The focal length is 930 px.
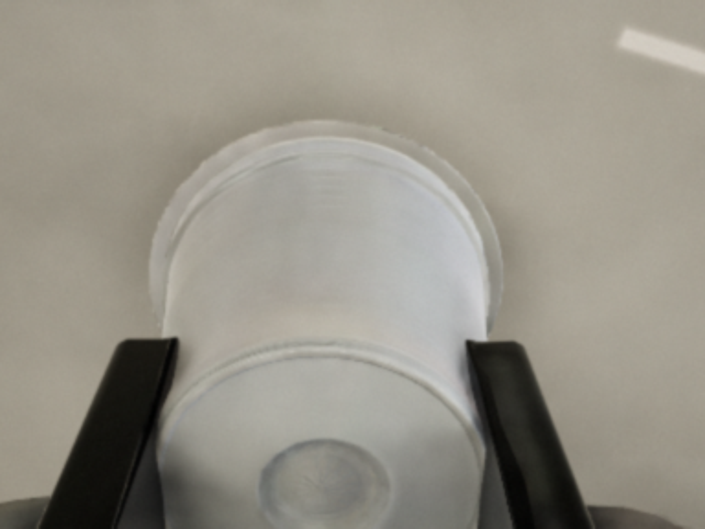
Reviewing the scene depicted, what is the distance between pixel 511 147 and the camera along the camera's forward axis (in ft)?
0.52

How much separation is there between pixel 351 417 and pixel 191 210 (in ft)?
0.14

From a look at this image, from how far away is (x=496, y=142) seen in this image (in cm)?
15.7

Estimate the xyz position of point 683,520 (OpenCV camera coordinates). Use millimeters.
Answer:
(70, 54, 198)

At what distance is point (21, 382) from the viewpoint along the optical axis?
17.5 cm

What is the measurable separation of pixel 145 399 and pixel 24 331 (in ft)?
0.27

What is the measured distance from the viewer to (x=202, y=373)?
0.09m

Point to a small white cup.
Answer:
(313,357)

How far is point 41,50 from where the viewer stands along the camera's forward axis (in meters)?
0.15

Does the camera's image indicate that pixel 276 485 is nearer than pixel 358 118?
Yes

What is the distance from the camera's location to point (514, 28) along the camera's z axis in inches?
5.82

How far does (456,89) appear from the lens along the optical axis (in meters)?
0.15

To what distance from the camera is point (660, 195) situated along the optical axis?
0.16 meters

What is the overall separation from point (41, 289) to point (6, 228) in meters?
0.01

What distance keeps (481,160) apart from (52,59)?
0.235 ft

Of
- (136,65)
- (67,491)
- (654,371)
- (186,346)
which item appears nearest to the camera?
(67,491)

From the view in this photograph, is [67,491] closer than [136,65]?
Yes

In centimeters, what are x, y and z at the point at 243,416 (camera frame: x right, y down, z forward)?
(-1.1, 1.6, 9.5)
